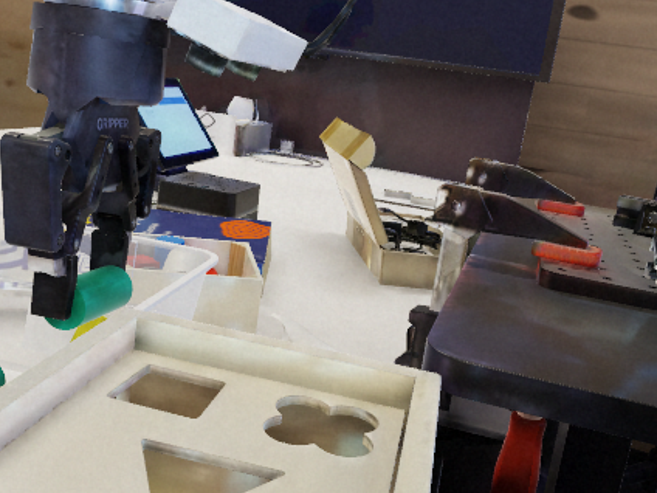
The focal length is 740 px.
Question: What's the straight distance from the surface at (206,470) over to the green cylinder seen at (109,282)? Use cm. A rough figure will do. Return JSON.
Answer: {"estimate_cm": 16}

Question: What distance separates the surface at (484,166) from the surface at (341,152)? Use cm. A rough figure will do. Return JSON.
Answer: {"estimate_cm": 31}

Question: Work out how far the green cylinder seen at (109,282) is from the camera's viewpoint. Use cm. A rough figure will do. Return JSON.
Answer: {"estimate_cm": 44}

